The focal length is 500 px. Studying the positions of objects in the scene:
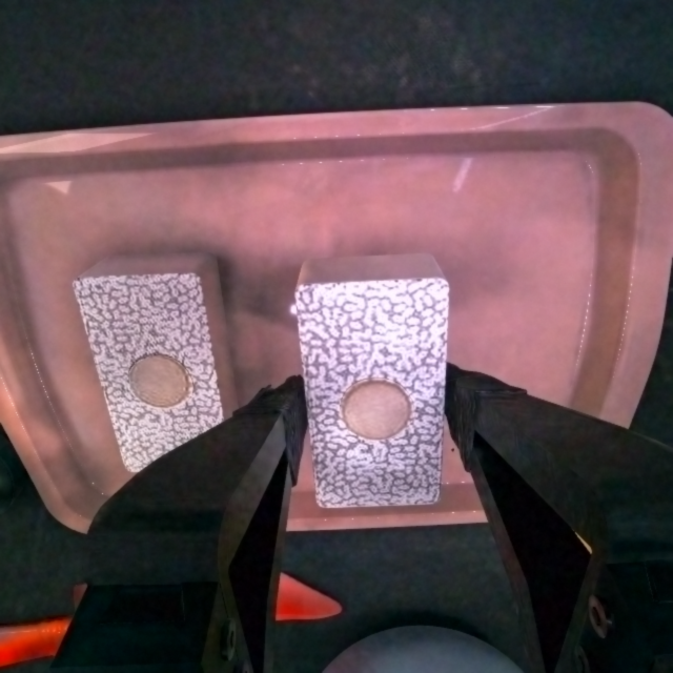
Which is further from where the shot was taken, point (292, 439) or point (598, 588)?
point (292, 439)

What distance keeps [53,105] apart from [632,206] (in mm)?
170

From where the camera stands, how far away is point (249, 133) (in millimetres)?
135

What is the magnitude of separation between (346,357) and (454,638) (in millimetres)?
162

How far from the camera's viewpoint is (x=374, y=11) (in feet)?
0.437

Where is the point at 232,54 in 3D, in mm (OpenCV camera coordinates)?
(-29, -78, 137)

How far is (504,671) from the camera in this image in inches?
8.10

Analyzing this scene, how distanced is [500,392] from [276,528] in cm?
5.9

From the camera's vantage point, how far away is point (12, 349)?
16.9 cm

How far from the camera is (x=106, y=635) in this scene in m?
0.064

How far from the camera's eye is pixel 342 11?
0.133 meters

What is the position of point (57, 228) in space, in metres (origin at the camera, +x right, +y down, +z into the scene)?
(-0.087, -0.034, 0.155)

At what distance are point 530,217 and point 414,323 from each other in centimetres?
6.3

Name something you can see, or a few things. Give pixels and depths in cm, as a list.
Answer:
- white block (380, 398): 12.9 cm

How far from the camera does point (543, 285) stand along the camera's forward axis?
16.4cm

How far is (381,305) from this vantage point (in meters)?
0.118

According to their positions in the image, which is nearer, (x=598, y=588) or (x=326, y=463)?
(x=598, y=588)

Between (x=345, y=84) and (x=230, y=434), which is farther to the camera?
(x=345, y=84)
